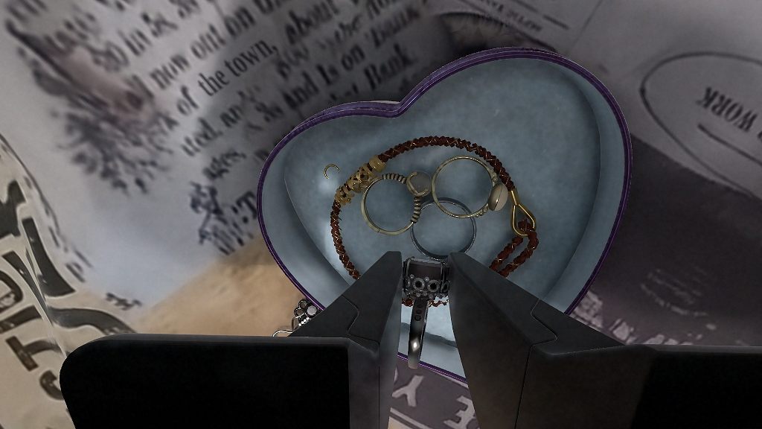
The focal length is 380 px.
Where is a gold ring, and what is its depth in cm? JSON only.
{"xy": [492, 201], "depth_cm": 11.4}
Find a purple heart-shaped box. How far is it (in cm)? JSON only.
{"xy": [329, 281], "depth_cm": 14.2}
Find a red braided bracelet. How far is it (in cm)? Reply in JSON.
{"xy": [527, 232], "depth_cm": 11.8}
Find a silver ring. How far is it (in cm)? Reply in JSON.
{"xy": [420, 279], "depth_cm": 10.1}
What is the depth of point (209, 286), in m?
0.155
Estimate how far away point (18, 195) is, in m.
0.134
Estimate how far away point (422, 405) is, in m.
0.169
